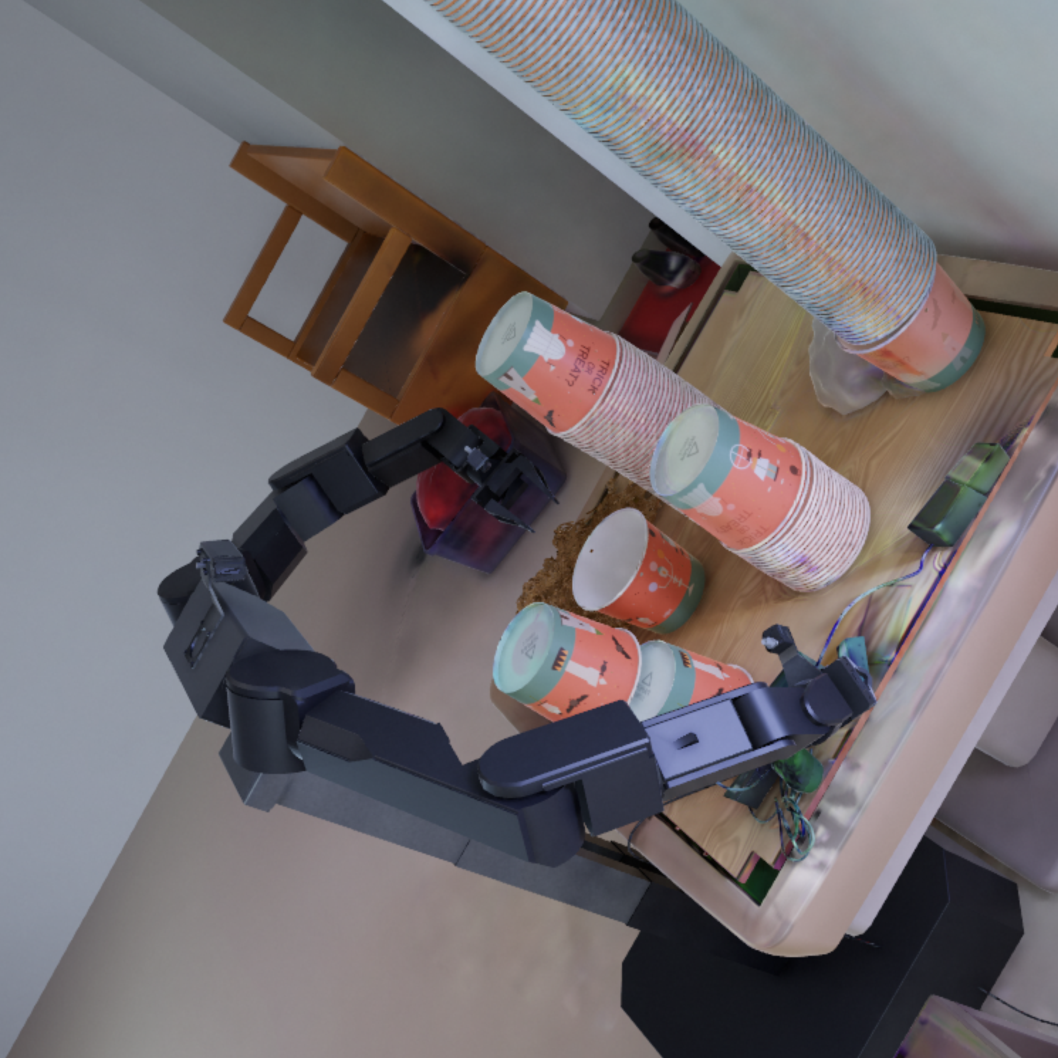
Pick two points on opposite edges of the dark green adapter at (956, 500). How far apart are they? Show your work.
Real size ≈ 14.6 cm
Opposite edges: (925, 542), (999, 445)
Size in pixels = √((999 − 925)² + (542 − 445)²) = 122 px
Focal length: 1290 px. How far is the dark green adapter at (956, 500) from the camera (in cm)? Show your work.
Distance = focal length × real size / size in pixels = 1290 × 14.6 / 122 = 154.4 cm
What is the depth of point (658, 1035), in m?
2.360
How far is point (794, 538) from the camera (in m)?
1.645
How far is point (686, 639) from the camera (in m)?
1.896
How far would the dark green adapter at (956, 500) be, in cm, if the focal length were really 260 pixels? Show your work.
Distance = focal length × real size / size in pixels = 260 × 14.6 / 122 = 31.1 cm
